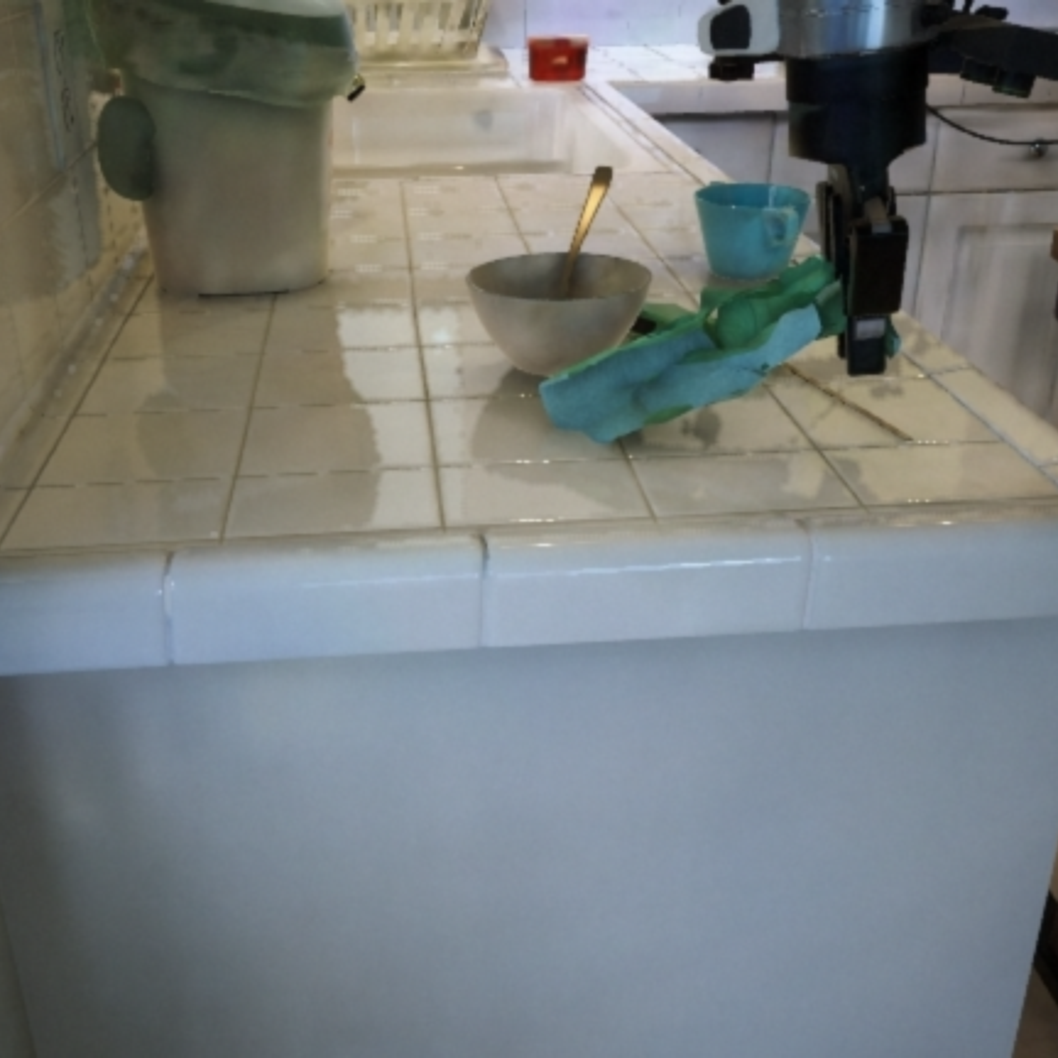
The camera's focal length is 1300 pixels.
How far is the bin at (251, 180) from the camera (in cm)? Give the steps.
Real size ≈ 18.3 cm
Edges: (95, 149), (333, 149)
Size in pixels = 333 - 95 = 238 px
Depth = focal length · real size / size in pixels = 1300 · 18.3 / 238 = 100.0 cm
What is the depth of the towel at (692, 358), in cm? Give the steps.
Real size ≈ 18.0 cm
Edges: (571, 430), (834, 276)
Size in pixels = √((834 - 571)² + (430 - 276)²) = 305 px
Depth = focal length · real size / size in pixels = 1300 · 18.0 / 305 = 76.7 cm
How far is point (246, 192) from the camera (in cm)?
102.3
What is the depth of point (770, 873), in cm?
76.0
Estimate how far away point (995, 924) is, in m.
0.795
